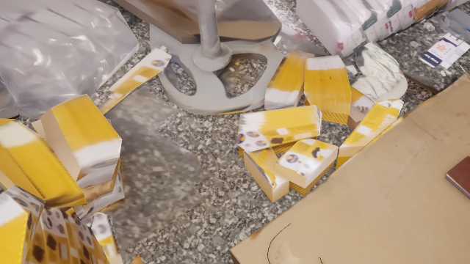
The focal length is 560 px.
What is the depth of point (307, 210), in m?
1.343
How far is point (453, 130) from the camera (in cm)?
145.4
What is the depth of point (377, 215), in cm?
133.2
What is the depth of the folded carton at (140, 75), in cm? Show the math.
Actual size ~ 22.0 cm
Edges: (115, 97), (167, 52)
Size in the image = sqrt((167 - 115)**2 + (97 - 52)**2) = 69 px
Depth = focal length * actual size / size in the image = 560 * 22.0 / 69 = 178.6 cm
